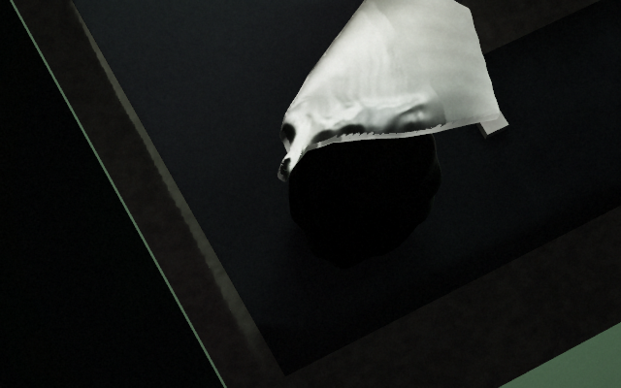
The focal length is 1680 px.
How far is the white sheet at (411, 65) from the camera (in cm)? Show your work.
Real size ≈ 41.7 cm
Opposite edges: (293, 100), (480, 45)
Size in pixels = √((480 − 293)² + (100 − 45)²) = 195 px
Distance from the camera = focal length × real size / size in pixels = 1680 × 41.7 / 195 = 359.3 cm
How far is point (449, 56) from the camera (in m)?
3.527
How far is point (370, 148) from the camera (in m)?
3.550
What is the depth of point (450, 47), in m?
3.532
